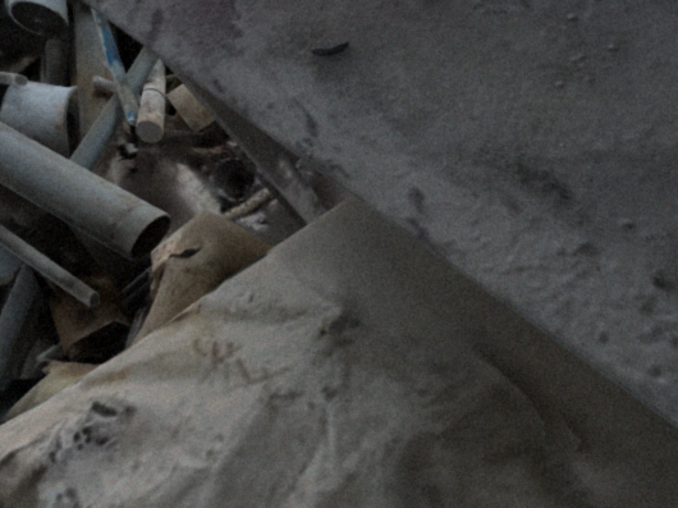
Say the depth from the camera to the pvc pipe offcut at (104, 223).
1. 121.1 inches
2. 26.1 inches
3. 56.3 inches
2.
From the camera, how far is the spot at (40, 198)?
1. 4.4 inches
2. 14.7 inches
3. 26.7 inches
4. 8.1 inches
3.
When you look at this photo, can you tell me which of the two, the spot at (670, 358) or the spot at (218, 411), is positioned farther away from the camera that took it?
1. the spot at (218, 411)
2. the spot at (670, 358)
1.
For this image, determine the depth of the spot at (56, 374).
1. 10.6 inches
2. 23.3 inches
2.
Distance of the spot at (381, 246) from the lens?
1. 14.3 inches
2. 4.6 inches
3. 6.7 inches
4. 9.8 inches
4.
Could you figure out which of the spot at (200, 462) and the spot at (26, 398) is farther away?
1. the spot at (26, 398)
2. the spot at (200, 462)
1.
